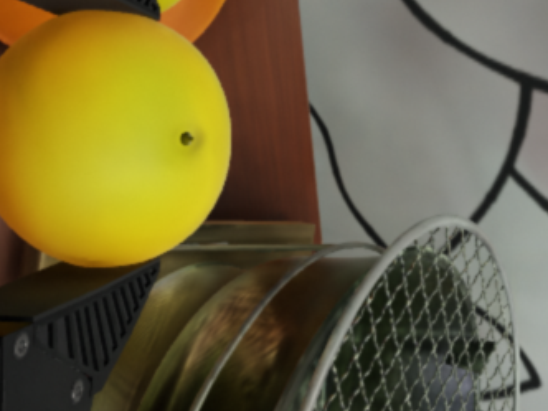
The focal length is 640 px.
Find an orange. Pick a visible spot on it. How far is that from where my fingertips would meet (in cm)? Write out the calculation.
Where the fingertips would meet: at (129, 139), depth ≈ 20.5 cm
Orange: at (121, 136), depth ≈ 16.0 cm
Ahead = object depth - fingertip depth = 16.0 - 20.5 = -4.5 cm
Right of the fingertips ≈ 1.3 cm
Down from the fingertips ≈ -0.1 cm
Total distance = sqrt(ahead^2 + right^2 + down^2) = sqrt((-4.5)^2 + 1.3^2 + (-0.1)^2) = 4.7 cm
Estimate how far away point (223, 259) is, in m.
0.39
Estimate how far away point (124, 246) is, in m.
0.17
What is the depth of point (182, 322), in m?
0.31
